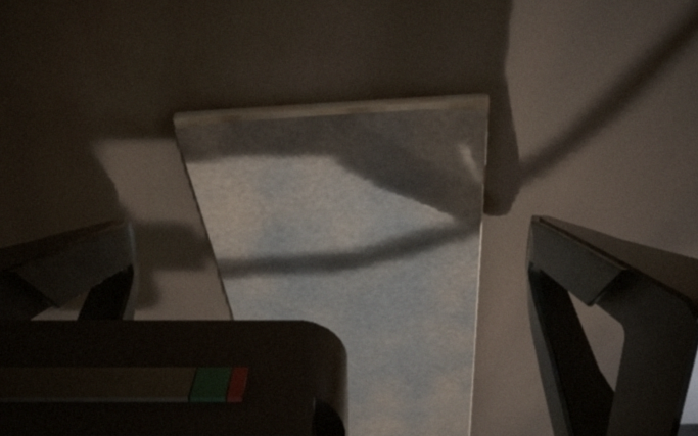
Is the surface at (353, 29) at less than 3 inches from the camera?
nope
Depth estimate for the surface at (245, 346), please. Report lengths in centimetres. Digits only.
9.1
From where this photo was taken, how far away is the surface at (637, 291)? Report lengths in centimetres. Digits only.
11.5
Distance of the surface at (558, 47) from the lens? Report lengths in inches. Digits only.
6.0
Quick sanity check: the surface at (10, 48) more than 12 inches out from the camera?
nope
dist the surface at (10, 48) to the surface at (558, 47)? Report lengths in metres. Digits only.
0.104
